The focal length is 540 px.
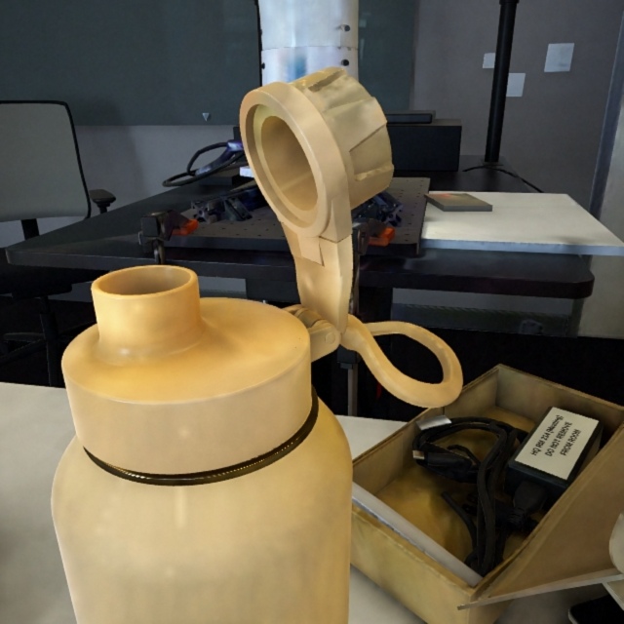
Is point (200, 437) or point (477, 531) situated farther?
point (477, 531)

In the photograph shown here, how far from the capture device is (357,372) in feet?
1.761

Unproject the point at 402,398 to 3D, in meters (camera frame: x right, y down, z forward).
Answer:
(0.027, 0.026, 0.166)

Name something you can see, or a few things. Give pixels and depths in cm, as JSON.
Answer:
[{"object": "power adapter cables", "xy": [557, 459], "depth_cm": 41.7}]

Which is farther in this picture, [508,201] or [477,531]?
[508,201]

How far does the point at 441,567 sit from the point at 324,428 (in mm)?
197

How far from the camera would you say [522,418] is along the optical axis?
1.724 feet

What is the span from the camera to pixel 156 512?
0.132 metres

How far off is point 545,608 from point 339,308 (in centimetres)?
28.6

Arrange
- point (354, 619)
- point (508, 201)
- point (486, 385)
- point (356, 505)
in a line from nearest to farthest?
point (354, 619)
point (356, 505)
point (486, 385)
point (508, 201)

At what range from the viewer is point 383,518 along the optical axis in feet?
1.129

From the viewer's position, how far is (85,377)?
0.134m

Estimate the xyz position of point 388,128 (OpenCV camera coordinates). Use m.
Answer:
(0.155, -0.372, 1.103)

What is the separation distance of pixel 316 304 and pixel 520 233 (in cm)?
46.6

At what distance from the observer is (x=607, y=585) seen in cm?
28.7

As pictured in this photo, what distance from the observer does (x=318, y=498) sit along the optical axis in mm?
146

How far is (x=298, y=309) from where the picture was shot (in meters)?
0.181

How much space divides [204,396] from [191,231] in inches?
19.08
